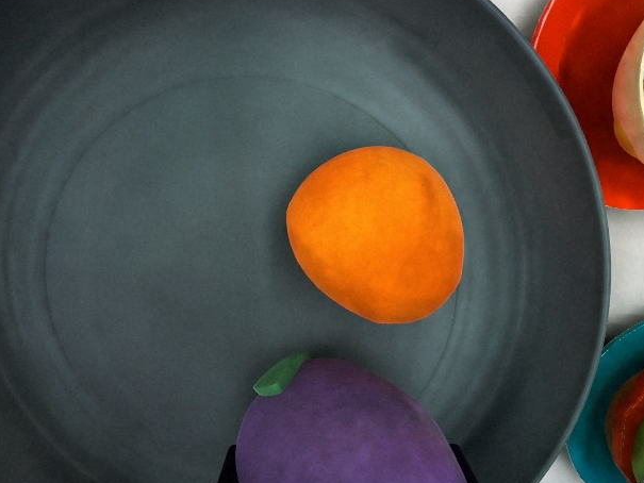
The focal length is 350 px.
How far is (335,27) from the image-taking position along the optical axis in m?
0.126

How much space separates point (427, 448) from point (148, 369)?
4.65 inches

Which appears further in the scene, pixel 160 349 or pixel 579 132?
pixel 160 349

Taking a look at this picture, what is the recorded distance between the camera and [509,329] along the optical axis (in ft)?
0.480

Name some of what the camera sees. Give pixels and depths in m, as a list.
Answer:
- orange fruit [341,232]: 0.095 m

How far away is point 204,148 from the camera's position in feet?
0.440

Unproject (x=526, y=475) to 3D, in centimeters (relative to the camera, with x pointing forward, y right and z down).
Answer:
(12.9, 7.6, 8.7)

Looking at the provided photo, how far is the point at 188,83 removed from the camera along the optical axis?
130mm

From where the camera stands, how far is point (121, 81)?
12.9 centimetres

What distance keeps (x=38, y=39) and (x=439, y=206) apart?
142mm

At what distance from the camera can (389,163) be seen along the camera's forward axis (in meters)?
0.103

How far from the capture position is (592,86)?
0.446 feet

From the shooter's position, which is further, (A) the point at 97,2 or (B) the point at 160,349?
(B) the point at 160,349

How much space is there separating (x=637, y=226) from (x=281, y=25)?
16.8 cm

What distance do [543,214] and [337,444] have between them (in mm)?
105

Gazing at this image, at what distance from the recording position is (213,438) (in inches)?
6.13

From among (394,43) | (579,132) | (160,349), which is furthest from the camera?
(160,349)

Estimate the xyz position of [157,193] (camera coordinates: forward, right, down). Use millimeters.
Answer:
(137, -65, -19)
